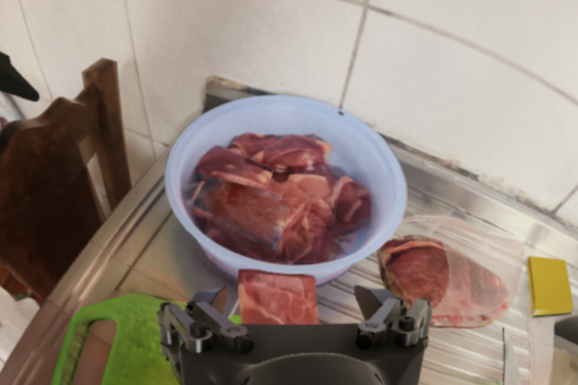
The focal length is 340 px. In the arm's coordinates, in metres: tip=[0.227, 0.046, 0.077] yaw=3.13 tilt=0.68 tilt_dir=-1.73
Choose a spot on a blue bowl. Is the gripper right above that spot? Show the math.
Blue bowl: pixel (314, 116)
Where the gripper would land: (276, 321)
Error right in the image ≈ 0.046 m
Error up in the image ≈ 0.249 m
Image right, in the arm's axes = (cos(yaw), sin(yaw)) = (cos(3.13), sin(3.13)) = (-1.000, 0.012)
Image up, in the arm's axes = (-sin(yaw), cos(yaw)) = (-0.012, -1.000)
Move = error right × image right + error up × image up = 0.046 × (-1.000, 0.012) + 0.249 × (-0.012, -1.000) = (-0.049, -0.248) m
Goal = tip + move = (0.227, 0.046) + (-0.049, -0.248) = (0.178, -0.202) m
Distance to move = √((-0.049)² + (-0.248)²) = 0.253 m
Lined up (within 0.02 m)? 0.253 ≥ 0.02, so no
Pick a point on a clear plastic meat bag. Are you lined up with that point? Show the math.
Clear plastic meat bag: pixel (497, 263)
Where the gripper would land: (276, 321)
Error right in the image ≈ 0.248 m
Error up in the image ≈ 0.046 m
Image right, in the arm's axes = (cos(yaw), sin(yaw)) = (cos(3.13), sin(3.13)) = (-1.000, 0.012)
Image up, in the arm's axes = (-sin(yaw), cos(yaw)) = (-0.012, -1.000)
Move = error right × image right + error up × image up = 0.248 × (-1.000, 0.012) + 0.046 × (-0.012, -1.000) = (-0.249, -0.043) m
Goal = tip + move = (0.227, 0.046) + (-0.249, -0.043) = (-0.022, 0.003) m
Distance to move = √((-0.249)² + (-0.043)²) = 0.253 m
Lined up (within 0.02 m)? 0.253 ≥ 0.02, so no
